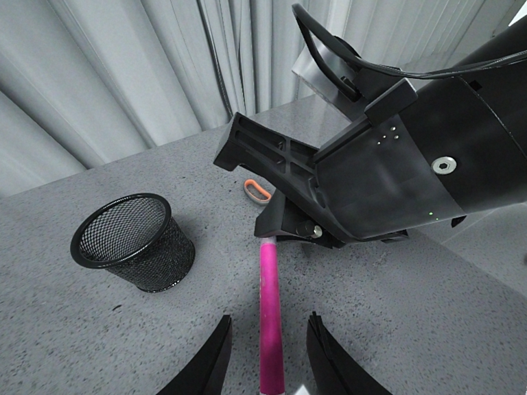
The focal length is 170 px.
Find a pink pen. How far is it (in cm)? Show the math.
Location: (272, 320)
Opposite edges: (260, 318), (280, 318)
Size in pixels = 280 - 260 = 20 px
True size ≈ 1.4 cm
Distance from the camera = focal length · true size / size in pixels = 170 · 1.4 / 20 = 11.9 cm
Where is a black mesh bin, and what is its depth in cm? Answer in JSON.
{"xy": [180, 253], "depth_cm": 21.3}
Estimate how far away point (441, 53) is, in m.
1.146
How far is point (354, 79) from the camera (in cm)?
10.7
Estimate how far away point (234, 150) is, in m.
0.072
